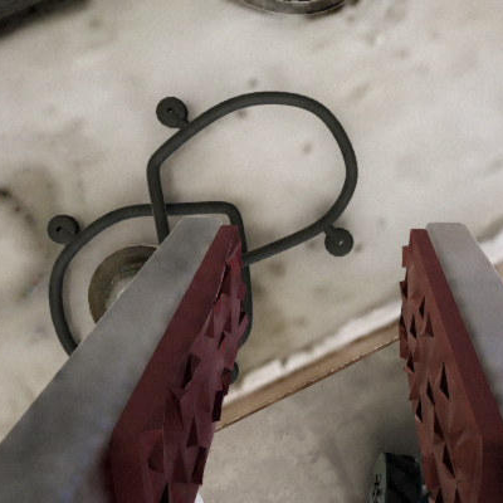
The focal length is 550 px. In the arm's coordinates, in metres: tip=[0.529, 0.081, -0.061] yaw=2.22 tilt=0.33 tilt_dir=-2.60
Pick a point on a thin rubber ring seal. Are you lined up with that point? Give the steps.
Thin rubber ring seal: pixel (55, 306)
Where the gripper would land: (319, 254)
Error right in the image ≈ -0.052 m
Error up in the image ≈ -0.011 m
Image right, in the arm's axes = (cos(yaw), sin(yaw)) = (cos(2.22), sin(2.22)) = (-0.605, 0.797)
Image up, in the arm's axes = (-sin(yaw), cos(yaw)) = (-0.797, -0.605)
Move = error right × image right + error up × image up = -0.052 × (-0.605, 0.797) + (-0.011) × (-0.797, -0.605) = (0.040, -0.035) m
Target = tip + move = (0.529, 0.081) + (0.040, -0.035) = (0.569, 0.046) m
Distance to move = √(0.040² + (-0.035)²) = 0.053 m
Lined up (within 0.02 m)? 0.053 ≥ 0.02, so no
